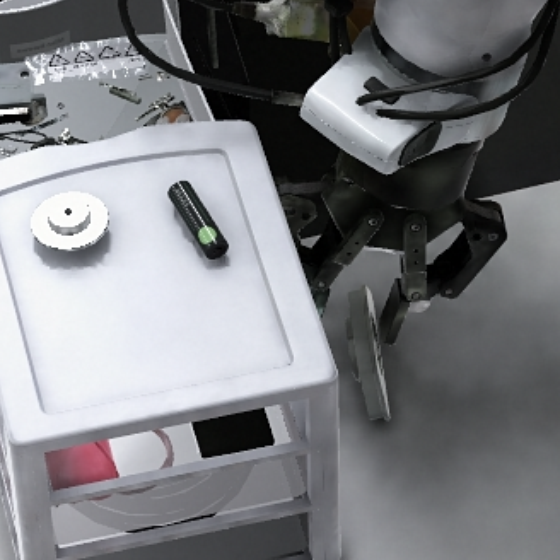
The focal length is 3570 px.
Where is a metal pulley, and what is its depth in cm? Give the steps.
Pixel: (67, 231)
Edge pixels: (30, 221), (108, 221)
Span in the image = 108 − 30 = 78 px
Real span ≈ 4.4 cm
Depth = focal length × real span / span in the image = 3570 × 4.4 / 78 = 201.4 cm
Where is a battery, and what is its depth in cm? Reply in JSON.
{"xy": [183, 204], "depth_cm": 197.3}
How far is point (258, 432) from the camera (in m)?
2.013
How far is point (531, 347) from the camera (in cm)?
212.2
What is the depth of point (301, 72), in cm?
333.3
